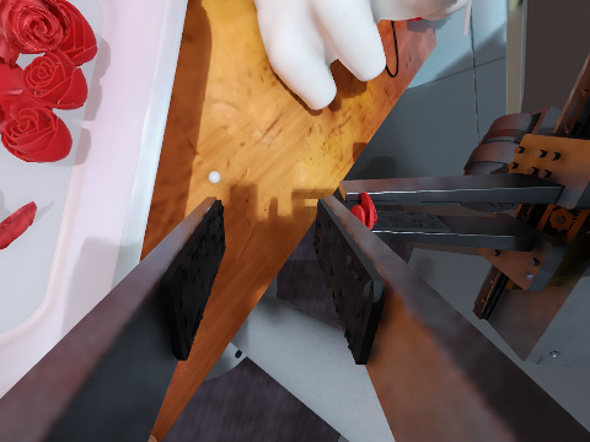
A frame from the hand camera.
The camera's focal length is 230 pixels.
How far back from the lens is the loose red roses seen at column 1, row 104? Reply in plain English.
Answer: 0.098 m, roughly.
In the actual world, the spot at column 106, row 217 is how far from the loose red roses seen at column 1, row 104? Reply in plain English.
Answer: My estimate is 0.084 m.
Of the spot at column 5, row 307 and the spot at column 331, row 384, which has the smaller depth? Reply in plain English.
Answer: The spot at column 5, row 307 is in front.
Depth to the spot at column 338, row 372, please. Reply in plain English.
Answer: About 0.387 m from the camera.
How far does the spot at column 167, row 103 lie from the point of view of this shot? Reply in plain English.
Answer: It's roughly 0.108 m from the lens.
How far off is the spot at column 433, row 238 from whoever took this picture? Reply in plain English.
Answer: The spot at column 433, row 238 sits about 0.133 m away.
